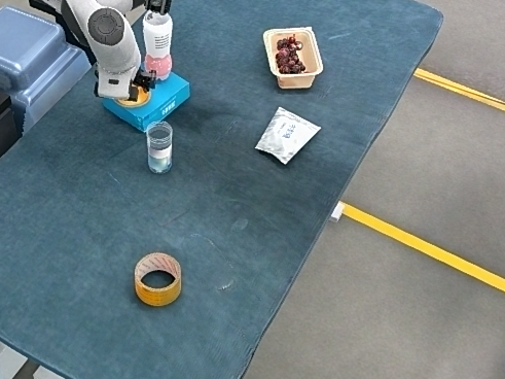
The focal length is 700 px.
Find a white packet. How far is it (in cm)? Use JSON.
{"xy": [282, 139], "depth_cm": 161.0}
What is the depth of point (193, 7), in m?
1.957
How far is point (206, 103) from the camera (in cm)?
172.8
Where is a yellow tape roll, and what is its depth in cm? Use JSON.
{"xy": [164, 296], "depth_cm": 135.5}
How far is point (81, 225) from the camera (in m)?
1.495
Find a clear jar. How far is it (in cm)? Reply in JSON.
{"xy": [164, 162], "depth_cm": 155.4}
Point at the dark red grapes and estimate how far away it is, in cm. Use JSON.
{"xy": [288, 48], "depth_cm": 177.9}
